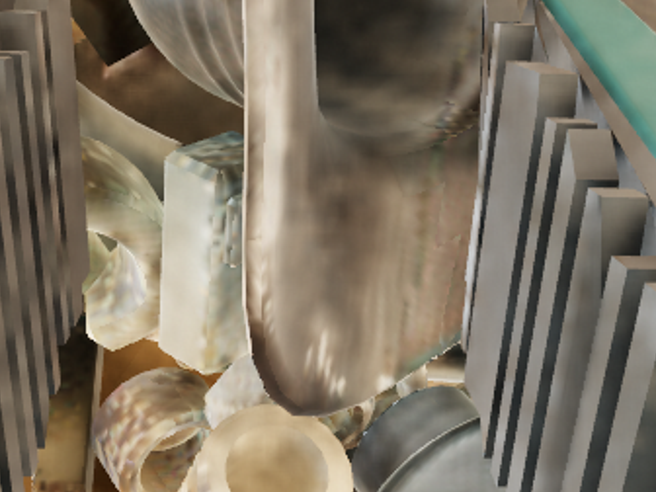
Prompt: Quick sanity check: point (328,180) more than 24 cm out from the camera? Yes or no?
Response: No

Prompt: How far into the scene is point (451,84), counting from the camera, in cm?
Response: It's roughly 13.4 cm from the lens.

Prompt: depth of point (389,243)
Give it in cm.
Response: Point (389,243) sits about 11.7 cm away.

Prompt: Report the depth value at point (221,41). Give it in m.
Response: 0.118 m or so.

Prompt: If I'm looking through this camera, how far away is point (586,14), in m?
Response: I'd say 0.067 m.

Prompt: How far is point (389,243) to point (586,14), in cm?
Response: They're about 5.2 cm apart.

